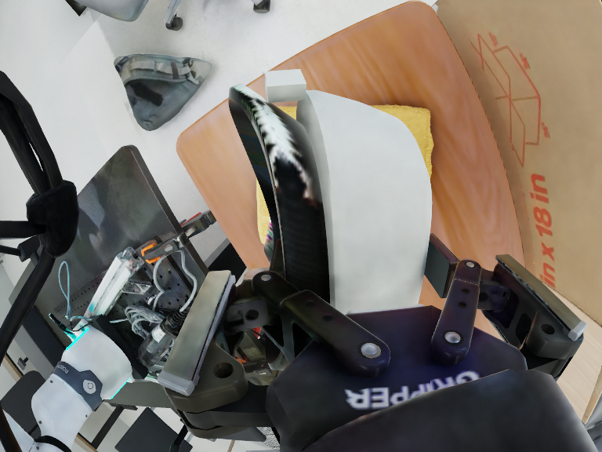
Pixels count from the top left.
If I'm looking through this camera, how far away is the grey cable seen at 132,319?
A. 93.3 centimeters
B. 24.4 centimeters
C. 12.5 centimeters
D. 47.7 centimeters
D.

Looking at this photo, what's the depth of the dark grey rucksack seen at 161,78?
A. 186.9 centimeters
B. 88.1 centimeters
B.

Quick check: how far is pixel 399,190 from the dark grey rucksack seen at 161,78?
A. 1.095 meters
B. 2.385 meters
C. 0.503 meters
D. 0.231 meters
A.

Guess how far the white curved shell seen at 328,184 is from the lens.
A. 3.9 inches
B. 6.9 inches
A.

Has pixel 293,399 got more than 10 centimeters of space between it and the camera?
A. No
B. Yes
A.

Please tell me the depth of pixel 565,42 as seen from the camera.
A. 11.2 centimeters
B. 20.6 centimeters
A.

